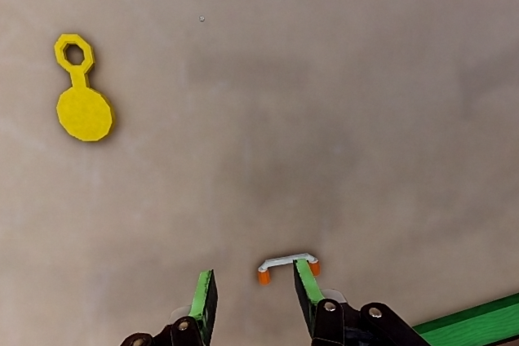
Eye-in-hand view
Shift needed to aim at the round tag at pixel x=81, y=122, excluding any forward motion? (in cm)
12.1cm left; 9.9cm up.
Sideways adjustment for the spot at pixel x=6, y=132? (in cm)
18.0cm left.
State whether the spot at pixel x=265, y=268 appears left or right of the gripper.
Right.
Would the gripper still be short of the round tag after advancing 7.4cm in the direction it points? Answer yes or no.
No.
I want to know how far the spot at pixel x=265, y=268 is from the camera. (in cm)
Around 20.5cm.
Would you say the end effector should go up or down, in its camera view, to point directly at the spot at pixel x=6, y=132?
Up.
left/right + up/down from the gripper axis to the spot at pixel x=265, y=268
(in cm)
1.2cm right; 2.6cm down.
